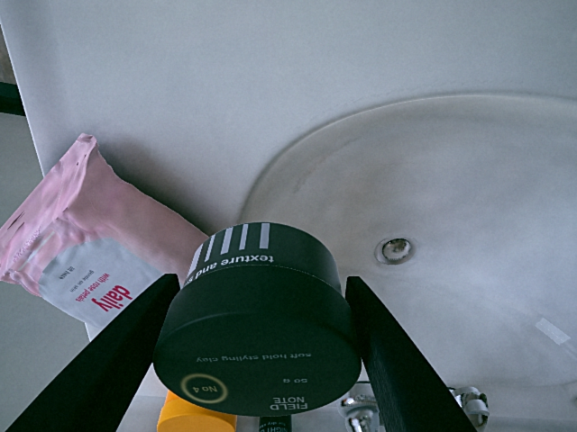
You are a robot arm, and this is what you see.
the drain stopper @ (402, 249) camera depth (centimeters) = 40
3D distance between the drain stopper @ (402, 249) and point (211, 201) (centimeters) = 29
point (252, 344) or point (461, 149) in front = point (252, 344)
